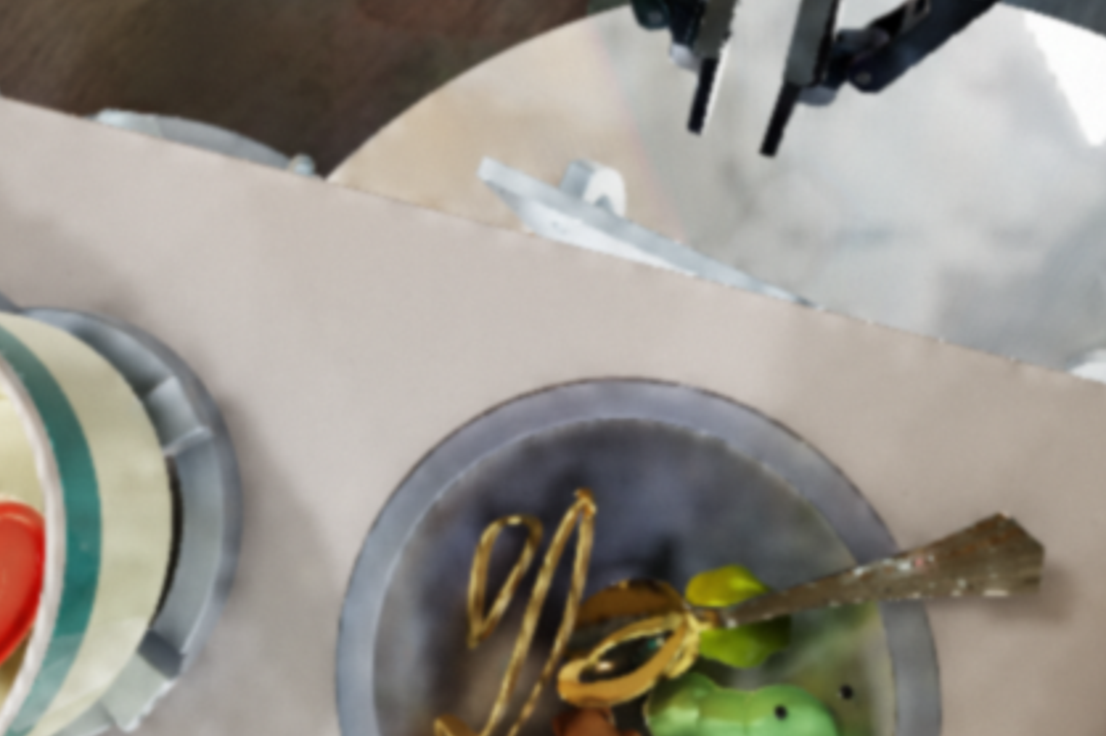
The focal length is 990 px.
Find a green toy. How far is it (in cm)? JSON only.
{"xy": [781, 732], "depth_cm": 28.1}
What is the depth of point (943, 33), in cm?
31.5
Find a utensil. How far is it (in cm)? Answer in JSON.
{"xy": [945, 565], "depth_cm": 24.5}
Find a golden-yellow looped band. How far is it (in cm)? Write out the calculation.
Location: (570, 671)
Edge pixels: (568, 701), (690, 623)
Size in the image = √((690 − 568)² + (701 − 623)²) = 145 px
True size ≈ 4.4 cm
Distance = focal length × true size ÷ size in the image = 990 × 4.4 ÷ 145 = 30.0 cm
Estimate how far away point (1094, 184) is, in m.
0.697
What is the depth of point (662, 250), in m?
0.383
